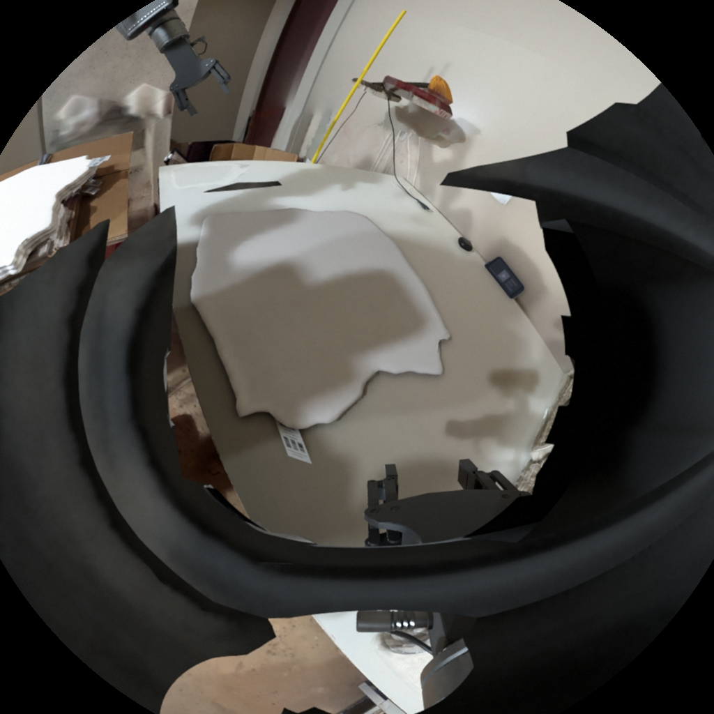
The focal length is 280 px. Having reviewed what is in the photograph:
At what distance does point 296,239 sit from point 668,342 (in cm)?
57.3

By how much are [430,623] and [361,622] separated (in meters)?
0.023

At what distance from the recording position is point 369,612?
0.219 ft

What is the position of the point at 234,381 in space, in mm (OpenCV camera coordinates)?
(-155, 31, 334)

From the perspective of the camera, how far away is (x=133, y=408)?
0.049ft

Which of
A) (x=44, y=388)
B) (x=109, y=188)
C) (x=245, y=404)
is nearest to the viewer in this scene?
(x=44, y=388)

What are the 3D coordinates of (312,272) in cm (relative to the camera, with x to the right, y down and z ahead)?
(-8.0, -15.1, 48.5)

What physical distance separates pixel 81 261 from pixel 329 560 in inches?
0.91

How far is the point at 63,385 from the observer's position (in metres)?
0.010

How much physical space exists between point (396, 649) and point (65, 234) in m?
0.844

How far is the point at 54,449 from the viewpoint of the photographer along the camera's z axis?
0.8cm

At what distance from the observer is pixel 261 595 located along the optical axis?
0.012m

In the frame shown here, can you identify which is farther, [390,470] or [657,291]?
[390,470]

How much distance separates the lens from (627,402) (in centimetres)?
1.1

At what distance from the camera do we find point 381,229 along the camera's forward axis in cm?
66.2

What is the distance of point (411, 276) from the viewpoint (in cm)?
60.0

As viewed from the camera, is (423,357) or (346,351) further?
(423,357)

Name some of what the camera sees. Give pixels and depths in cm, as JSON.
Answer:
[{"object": "dark blue phone", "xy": [513, 284], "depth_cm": 79.6}, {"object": "light grey cloth", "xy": [332, 329], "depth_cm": 43.7}, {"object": "yellow pole", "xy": [338, 116], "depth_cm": 67.1}]
